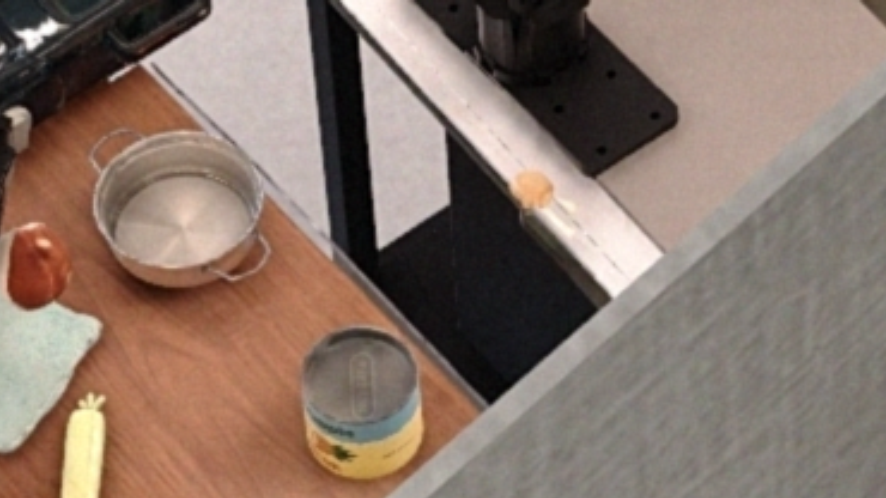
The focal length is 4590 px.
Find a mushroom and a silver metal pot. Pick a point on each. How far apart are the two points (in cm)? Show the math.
Mushroom: pixel (25, 252), depth ≈ 257.0 cm
Silver metal pot: pixel (152, 197), depth ≈ 269.4 cm
Gap in the image plane ≈ 7.8 cm
Depth gap = 269.4 - 257.0 = 12.4 cm
Total distance = √(gap in the image plane² + depth gap²) = √(7.8² + 12.4²) = 14.6 cm
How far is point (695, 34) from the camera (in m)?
2.730
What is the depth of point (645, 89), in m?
2.702
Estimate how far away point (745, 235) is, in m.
2.433
